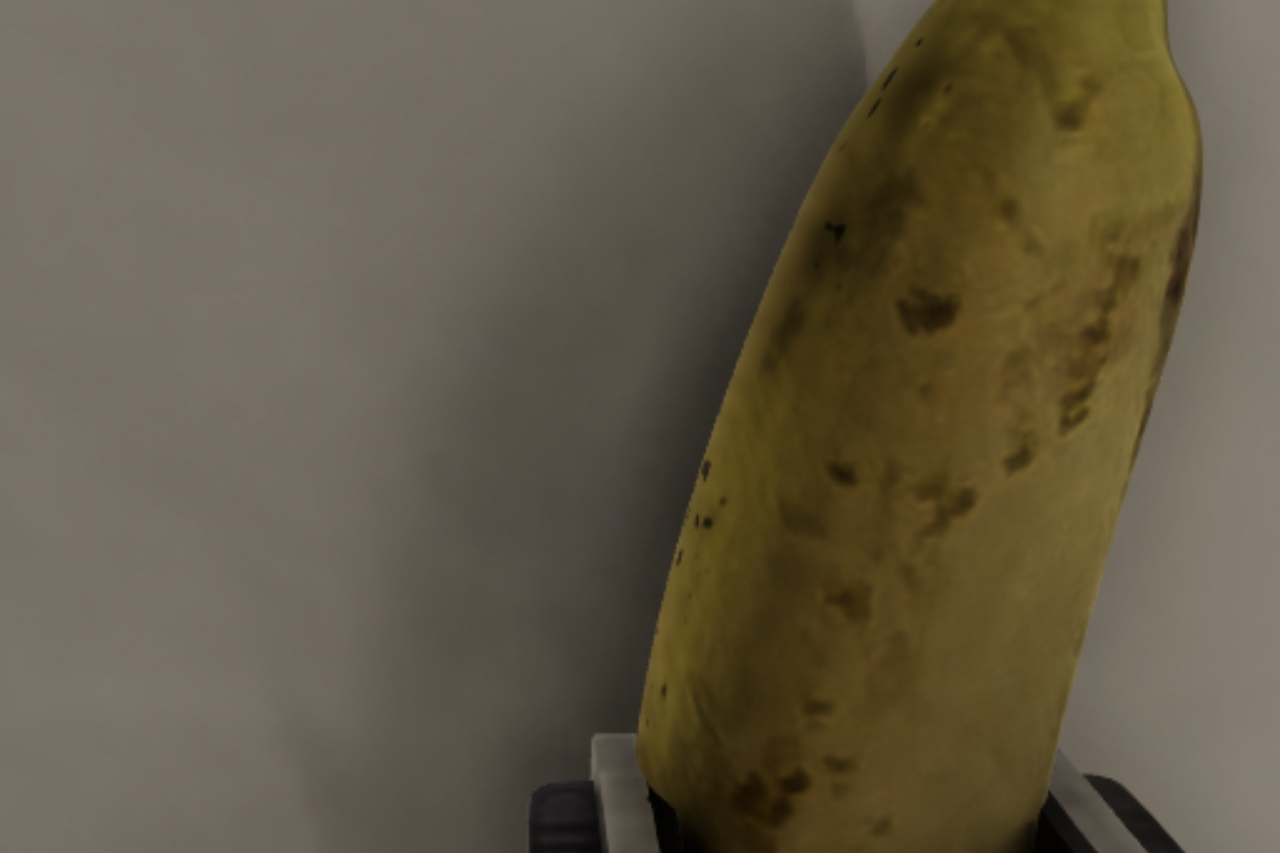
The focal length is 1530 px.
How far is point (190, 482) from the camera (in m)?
0.175
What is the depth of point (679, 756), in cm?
14.4
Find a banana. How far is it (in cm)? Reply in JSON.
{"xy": [994, 173], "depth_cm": 12.5}
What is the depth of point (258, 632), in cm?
18.0
